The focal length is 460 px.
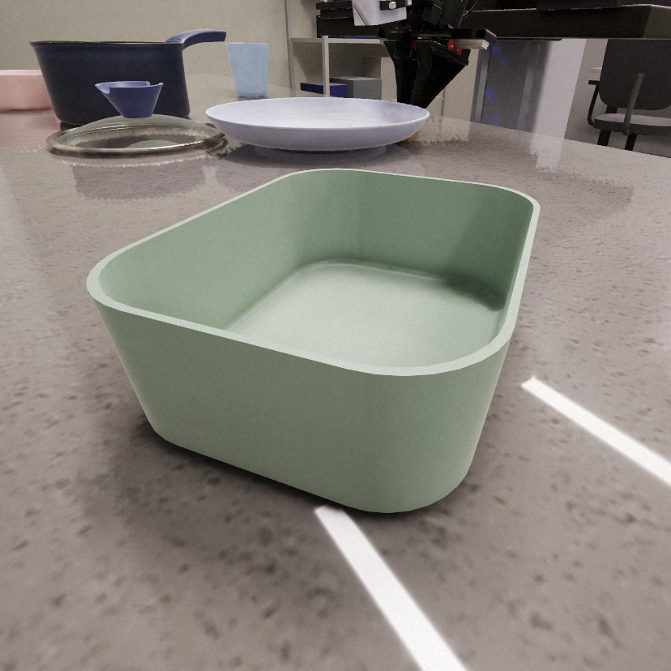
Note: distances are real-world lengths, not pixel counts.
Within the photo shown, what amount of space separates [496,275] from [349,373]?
12.3 cm

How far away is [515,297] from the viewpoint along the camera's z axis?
0.097 meters

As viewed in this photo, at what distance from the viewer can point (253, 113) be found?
0.524 metres

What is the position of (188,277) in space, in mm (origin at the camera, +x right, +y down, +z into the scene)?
(-45, -18, 144)

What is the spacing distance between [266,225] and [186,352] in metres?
0.094

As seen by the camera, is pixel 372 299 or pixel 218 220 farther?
pixel 372 299

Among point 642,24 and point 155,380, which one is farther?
point 642,24

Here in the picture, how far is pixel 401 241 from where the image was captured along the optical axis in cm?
19.8

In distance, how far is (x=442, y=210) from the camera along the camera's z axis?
0.604 ft

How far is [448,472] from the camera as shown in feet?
0.318

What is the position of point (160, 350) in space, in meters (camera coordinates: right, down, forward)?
(-0.036, 0.003, 0.098)

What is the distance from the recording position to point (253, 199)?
0.546ft

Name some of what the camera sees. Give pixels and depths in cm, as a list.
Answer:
- pink bowl [10, 87]: 63.6 cm
- pale green box [321, 368]: 8.0 cm
- glass pot lid [157, 138]: 43.5 cm
- light blue plate [328, 130]: 37.3 cm
- light blue cup [256, 69]: 82.0 cm

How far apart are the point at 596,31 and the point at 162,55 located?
1.763 ft

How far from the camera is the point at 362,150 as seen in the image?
17.24 inches

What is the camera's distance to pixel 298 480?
0.344 feet

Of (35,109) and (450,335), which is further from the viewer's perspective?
(35,109)

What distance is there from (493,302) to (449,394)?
11.0 cm
